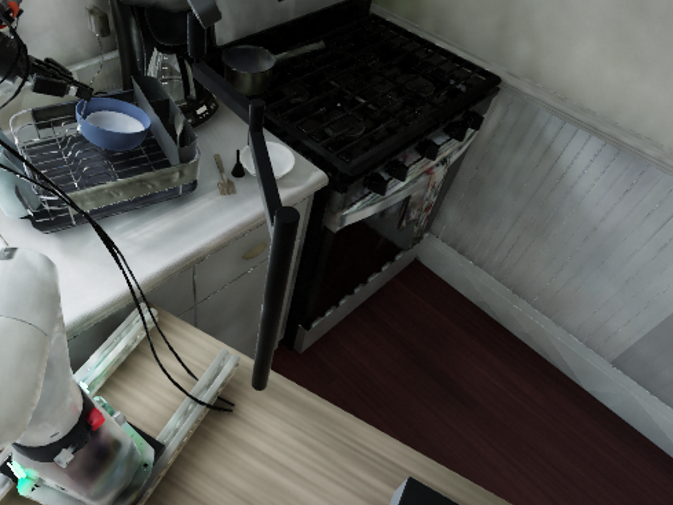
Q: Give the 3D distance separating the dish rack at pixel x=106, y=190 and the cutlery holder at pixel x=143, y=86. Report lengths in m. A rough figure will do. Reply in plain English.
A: The actual distance between the dish rack at pixel x=106, y=190 and the cutlery holder at pixel x=143, y=86 is close to 0.4 metres.
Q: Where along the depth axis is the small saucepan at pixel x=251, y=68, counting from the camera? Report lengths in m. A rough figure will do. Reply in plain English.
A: The camera is separated from the small saucepan at pixel x=251, y=68 by 1.5 metres.
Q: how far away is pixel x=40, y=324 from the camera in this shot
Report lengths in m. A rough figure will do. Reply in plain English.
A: The estimated depth of pixel x=40, y=324 from the camera is 0.5 metres.
